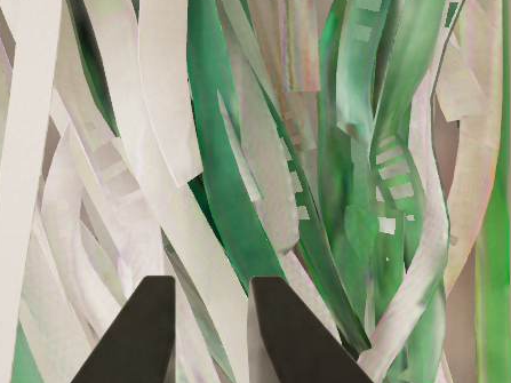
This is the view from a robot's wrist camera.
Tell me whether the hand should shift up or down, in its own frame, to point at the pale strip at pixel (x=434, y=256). down
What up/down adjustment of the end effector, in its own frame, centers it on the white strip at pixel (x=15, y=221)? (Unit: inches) down: 1.0
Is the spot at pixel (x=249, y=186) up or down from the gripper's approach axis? down
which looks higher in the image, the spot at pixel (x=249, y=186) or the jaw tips The spot at pixel (x=249, y=186).
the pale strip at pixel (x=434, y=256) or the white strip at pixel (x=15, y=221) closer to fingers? white strip
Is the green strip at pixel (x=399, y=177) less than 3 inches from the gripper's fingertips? No.
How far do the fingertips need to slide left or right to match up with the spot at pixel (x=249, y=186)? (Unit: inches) right: 0.5
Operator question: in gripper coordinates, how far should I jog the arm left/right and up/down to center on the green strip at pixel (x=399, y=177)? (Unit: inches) right: 1.9, down: 1.3
